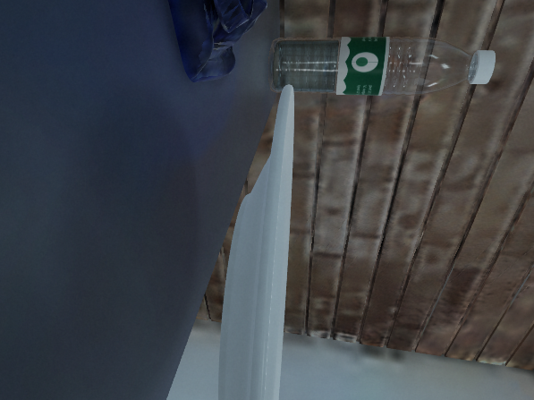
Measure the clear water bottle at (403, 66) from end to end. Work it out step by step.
Actual size ≈ 22.3 cm
Endpoints: (268, 66), (477, 66)
Size in pixels = 477 − 268 = 209 px
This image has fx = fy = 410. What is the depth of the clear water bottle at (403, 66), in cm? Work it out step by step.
Distance from the camera = focal length × actual size / size in pixels = 410 × 22.3 / 209 = 43.7 cm
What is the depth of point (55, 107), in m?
0.134
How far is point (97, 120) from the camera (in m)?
0.158
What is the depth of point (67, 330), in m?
0.153
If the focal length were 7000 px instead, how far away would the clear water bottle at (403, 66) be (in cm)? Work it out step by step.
Distance from the camera = focal length × actual size / size in pixels = 7000 × 22.3 / 209 = 746.9 cm
